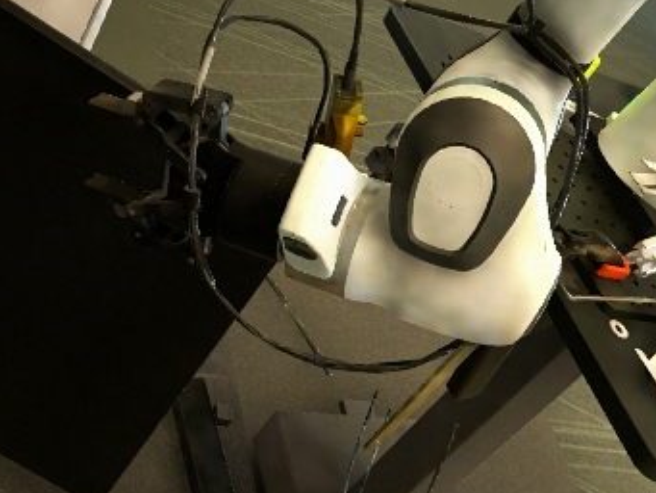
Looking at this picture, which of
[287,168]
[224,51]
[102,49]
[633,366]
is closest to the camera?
[287,168]

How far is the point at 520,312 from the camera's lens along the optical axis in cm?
58.0

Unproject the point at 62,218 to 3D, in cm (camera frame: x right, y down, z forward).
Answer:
(-29.4, -3.1, 97.7)

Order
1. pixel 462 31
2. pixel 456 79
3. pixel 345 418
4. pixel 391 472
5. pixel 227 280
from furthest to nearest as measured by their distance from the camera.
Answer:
pixel 345 418 > pixel 391 472 > pixel 462 31 > pixel 227 280 > pixel 456 79

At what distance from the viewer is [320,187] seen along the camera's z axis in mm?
558

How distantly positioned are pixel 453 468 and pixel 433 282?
73.9cm

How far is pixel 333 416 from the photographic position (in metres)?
1.531

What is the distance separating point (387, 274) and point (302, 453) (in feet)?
2.965

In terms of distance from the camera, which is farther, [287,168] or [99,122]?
[99,122]

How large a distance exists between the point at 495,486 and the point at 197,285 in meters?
1.030

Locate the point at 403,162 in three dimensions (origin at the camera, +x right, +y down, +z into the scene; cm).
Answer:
(4.7, -5.2, 55.3)

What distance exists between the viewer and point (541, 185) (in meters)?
0.560

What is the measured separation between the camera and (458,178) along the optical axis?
538mm

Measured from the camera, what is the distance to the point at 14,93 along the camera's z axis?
902 millimetres

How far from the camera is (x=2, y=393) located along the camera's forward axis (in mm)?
1163

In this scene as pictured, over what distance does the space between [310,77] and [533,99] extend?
6.680ft

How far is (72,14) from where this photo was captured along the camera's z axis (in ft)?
4.318

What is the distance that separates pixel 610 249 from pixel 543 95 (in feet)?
0.673

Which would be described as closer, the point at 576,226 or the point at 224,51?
the point at 576,226

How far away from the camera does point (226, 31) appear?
2499 millimetres

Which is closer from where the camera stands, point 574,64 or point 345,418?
point 574,64

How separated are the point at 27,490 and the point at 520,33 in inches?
39.49

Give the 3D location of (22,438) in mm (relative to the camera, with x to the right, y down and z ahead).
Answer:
(-419, 263, 1206)
